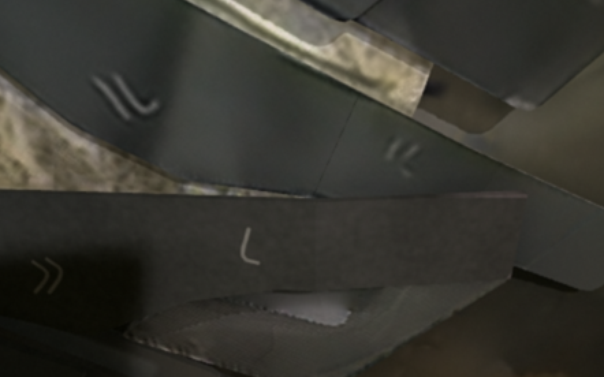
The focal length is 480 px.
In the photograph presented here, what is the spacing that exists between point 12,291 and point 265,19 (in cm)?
10.1

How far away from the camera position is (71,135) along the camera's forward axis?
126 millimetres

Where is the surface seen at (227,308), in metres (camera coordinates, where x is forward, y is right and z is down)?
(0.140, -0.021, 0.035)

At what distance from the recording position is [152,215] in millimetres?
124

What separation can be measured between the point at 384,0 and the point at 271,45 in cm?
2.8

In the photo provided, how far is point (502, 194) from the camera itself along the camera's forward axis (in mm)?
121

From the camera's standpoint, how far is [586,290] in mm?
142

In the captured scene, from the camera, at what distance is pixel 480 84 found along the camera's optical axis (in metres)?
0.115

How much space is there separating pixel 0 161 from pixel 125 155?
0.031m

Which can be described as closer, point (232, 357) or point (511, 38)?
point (511, 38)

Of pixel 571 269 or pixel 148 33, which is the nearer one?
pixel 148 33

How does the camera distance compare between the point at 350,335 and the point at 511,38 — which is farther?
the point at 350,335

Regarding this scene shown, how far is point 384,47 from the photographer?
0.116 m

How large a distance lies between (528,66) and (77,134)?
0.366 ft

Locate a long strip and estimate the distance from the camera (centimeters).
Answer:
[100,73], 11.7 centimeters

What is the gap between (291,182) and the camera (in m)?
0.124

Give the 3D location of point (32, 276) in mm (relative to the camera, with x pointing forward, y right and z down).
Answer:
(135, -73, 24)

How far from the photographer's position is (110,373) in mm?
147
